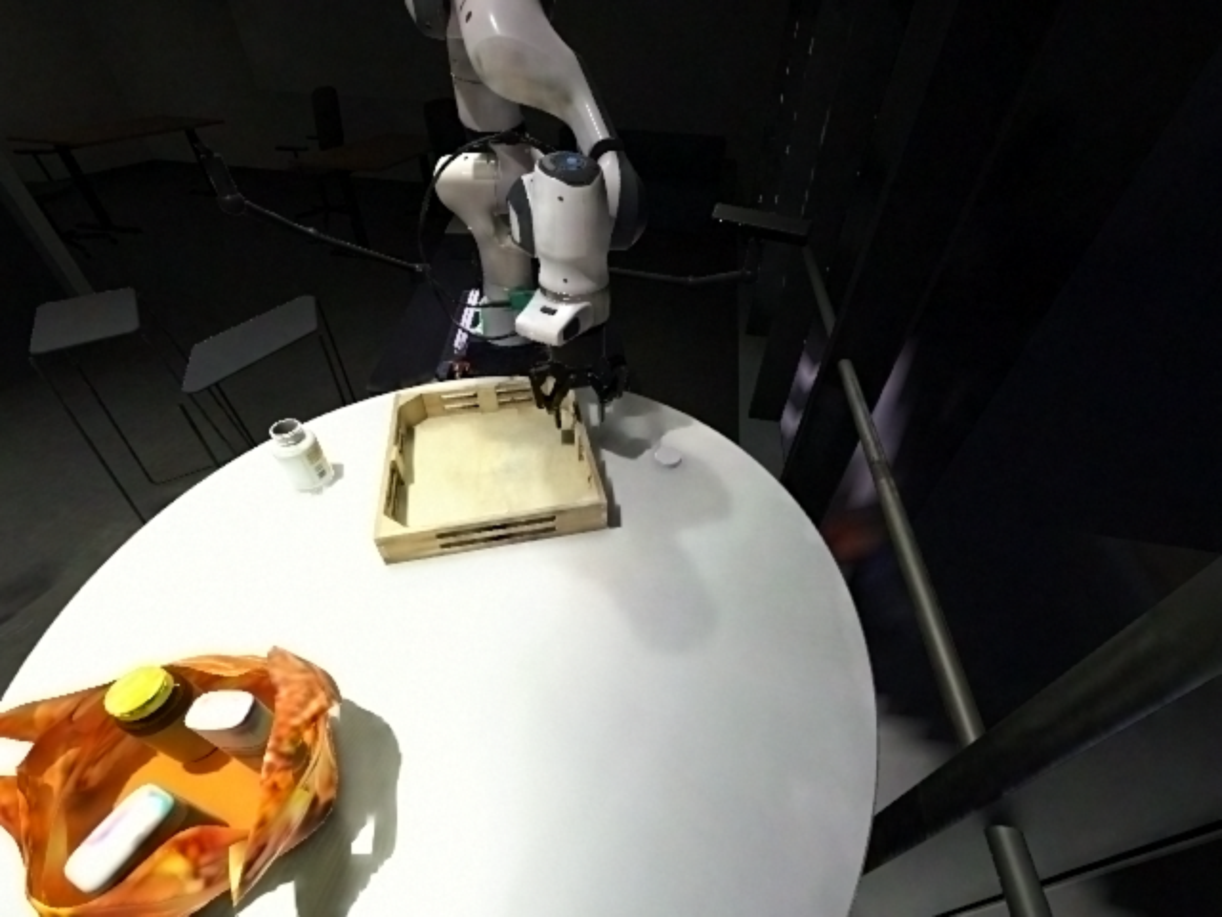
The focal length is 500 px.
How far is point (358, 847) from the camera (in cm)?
41.4
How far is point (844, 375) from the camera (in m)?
1.295
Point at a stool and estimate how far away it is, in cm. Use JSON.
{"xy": [231, 344], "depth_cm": 157.3}
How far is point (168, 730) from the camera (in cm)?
41.3
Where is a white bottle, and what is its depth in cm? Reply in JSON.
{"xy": [289, 438], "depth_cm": 65.3}
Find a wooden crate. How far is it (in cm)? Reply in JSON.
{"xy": [472, 488], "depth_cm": 71.5}
